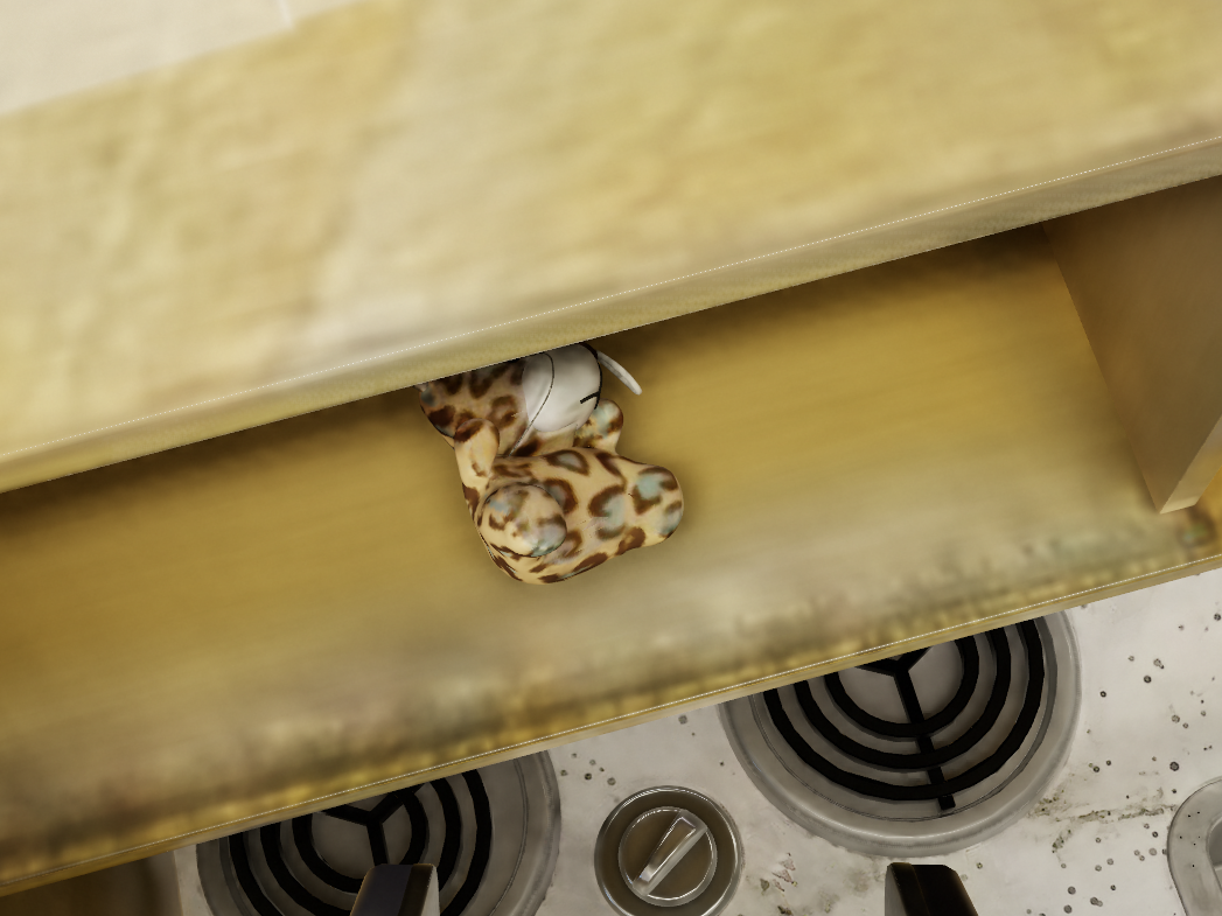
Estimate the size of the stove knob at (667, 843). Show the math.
True size ~ 3.6 cm
Endpoints: (667, 806), (667, 906)
Size in the image = 906 - 806 = 100 px
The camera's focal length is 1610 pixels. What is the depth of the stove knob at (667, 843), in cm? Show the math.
Depth = focal length * true size / size in the image = 1610 * 3.6 / 100 = 58.0 cm
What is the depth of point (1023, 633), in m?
0.591
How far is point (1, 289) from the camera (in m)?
0.198
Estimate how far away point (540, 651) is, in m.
0.362
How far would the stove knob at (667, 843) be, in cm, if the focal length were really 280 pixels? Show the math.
Depth = focal length * true size / size in the image = 280 * 3.6 / 100 = 10.1 cm
